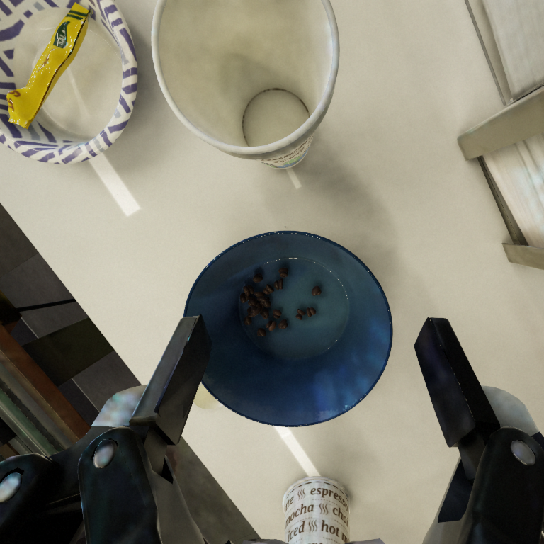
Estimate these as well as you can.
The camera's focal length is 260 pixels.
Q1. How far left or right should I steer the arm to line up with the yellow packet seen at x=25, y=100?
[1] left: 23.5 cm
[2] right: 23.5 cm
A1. [1] left: 23.5 cm

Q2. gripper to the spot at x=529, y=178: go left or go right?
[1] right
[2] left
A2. [1] right

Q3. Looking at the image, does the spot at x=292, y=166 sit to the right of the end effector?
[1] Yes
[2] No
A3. [2] No

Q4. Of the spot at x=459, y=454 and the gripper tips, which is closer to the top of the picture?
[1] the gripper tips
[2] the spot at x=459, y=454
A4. [1] the gripper tips

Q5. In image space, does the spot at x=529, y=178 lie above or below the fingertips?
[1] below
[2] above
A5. [2] above

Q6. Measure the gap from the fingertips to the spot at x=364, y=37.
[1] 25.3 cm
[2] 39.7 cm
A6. [1] 25.3 cm

